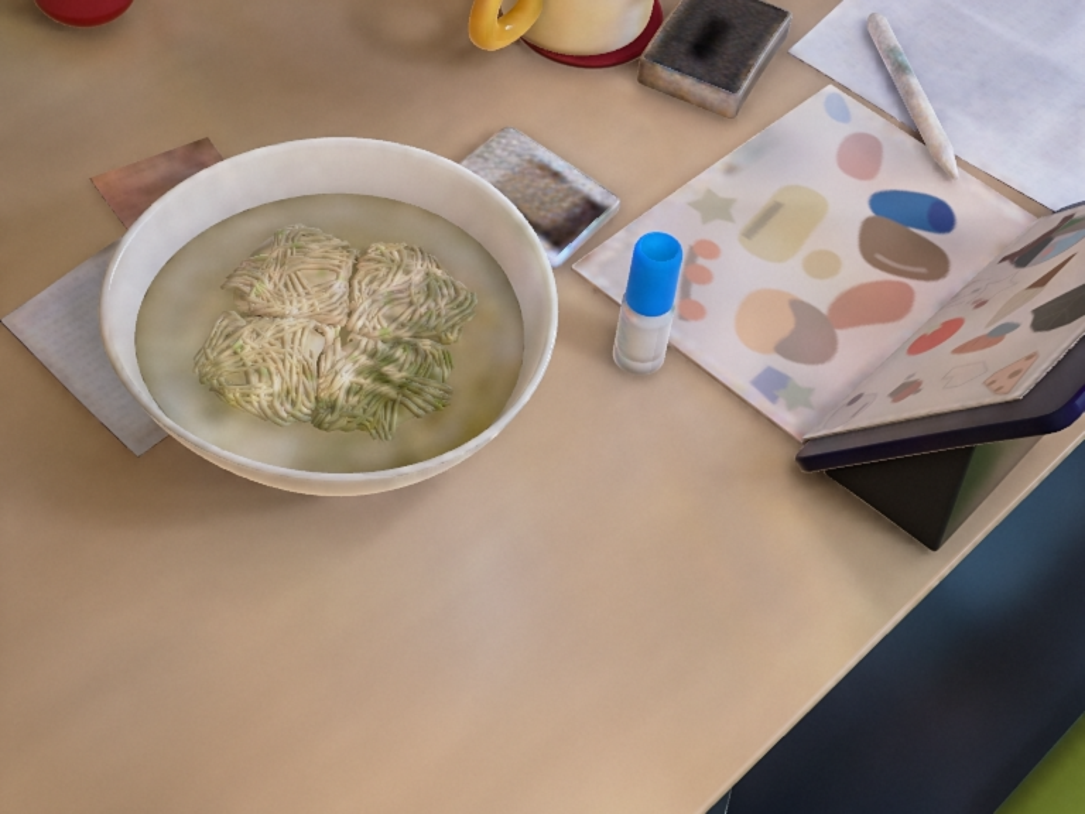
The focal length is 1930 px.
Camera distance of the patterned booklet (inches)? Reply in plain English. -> Close to 41.3 inches.
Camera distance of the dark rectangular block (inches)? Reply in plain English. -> Close to 44.0 inches.
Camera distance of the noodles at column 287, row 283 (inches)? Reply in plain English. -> Close to 35.8 inches.
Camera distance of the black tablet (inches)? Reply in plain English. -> Close to 36.4 inches.
